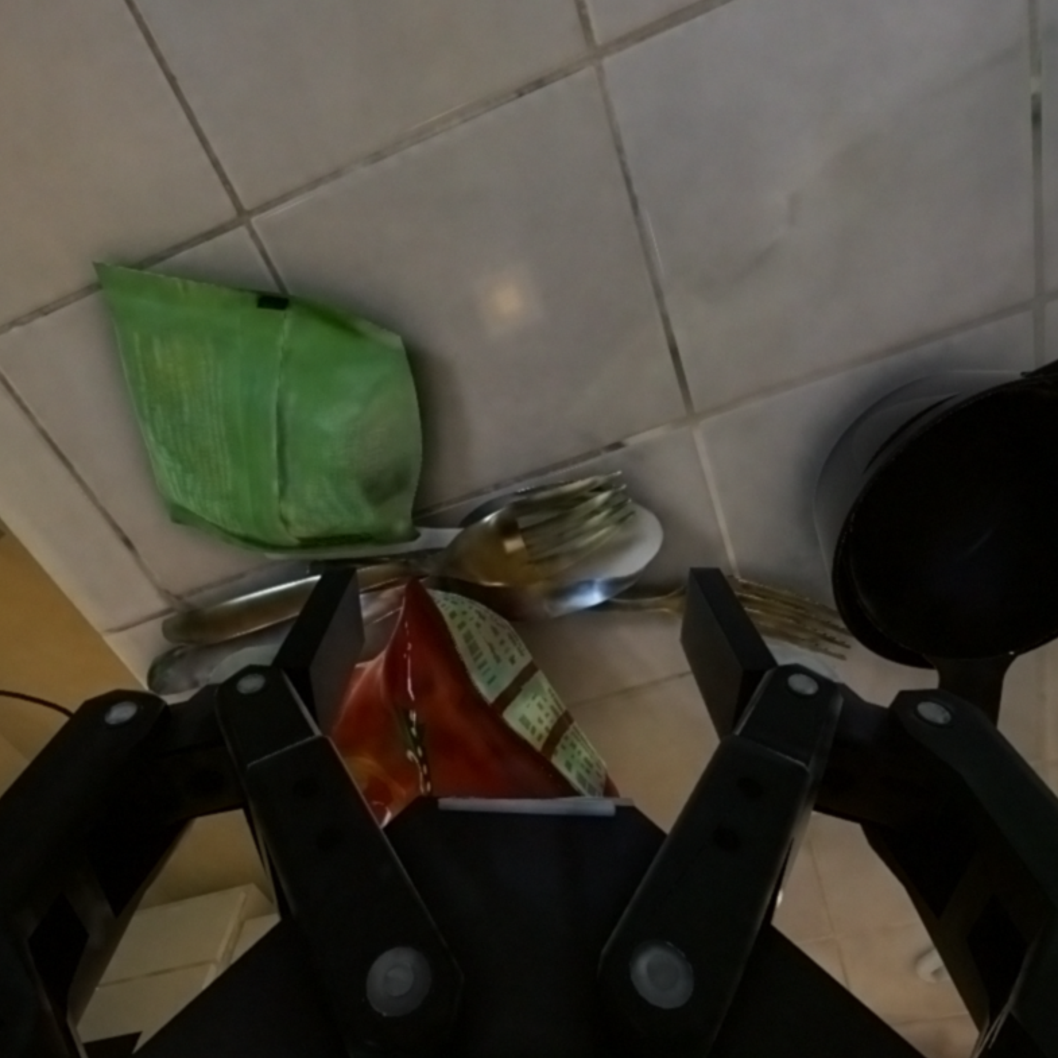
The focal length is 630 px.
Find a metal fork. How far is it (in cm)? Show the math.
Pixel: (480, 558)
Endpoints: (486, 517), (508, 586)
Span in pixels = √((508 - 486)² + (586 - 517)²) = 72 px
Real span ≈ 2.5 cm
Distance from the camera = focal length · real span / span in pixels = 630 · 2.5 / 72 = 21.9 cm
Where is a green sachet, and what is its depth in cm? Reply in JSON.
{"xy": [324, 415], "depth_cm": 19.4}
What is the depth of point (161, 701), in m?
0.102
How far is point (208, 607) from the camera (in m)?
0.250
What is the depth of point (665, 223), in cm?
19.2
